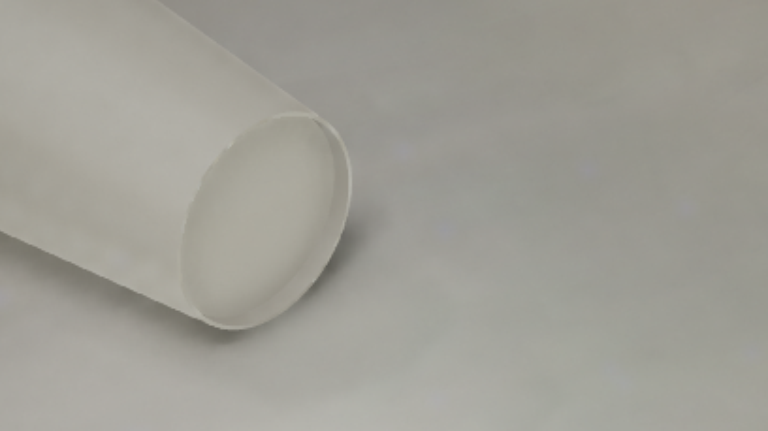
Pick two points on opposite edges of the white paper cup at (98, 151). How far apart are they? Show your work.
Physical size ≈ 6.5 cm
Edge pixels: (56, 255), (159, 3)
Size in the image = √((159 - 56)² + (255 - 3)²) = 272 px
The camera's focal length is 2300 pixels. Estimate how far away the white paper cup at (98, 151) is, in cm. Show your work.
Distance = focal length × physical size / size in the image = 2300 × 6.5 / 272 = 55.0 cm
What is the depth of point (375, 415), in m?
0.517
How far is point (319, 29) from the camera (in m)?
0.667
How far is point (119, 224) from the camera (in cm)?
52.3
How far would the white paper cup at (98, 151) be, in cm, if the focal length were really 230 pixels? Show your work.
Distance = focal length × physical size / size in the image = 230 × 6.5 / 272 = 5.5 cm
